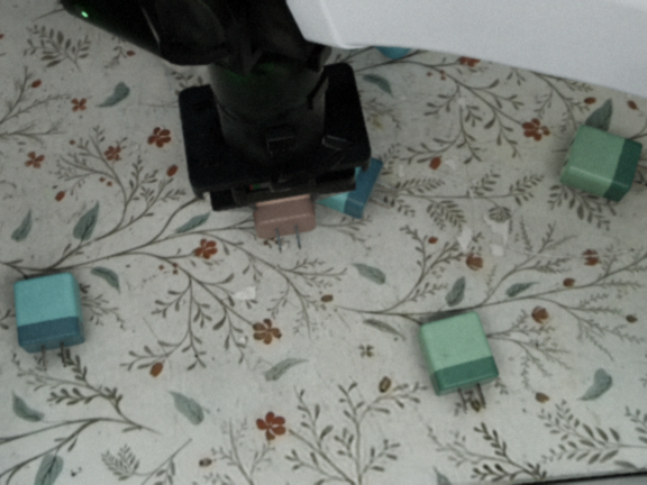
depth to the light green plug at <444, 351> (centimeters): 58
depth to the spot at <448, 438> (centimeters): 59
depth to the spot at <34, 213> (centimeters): 64
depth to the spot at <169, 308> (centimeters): 62
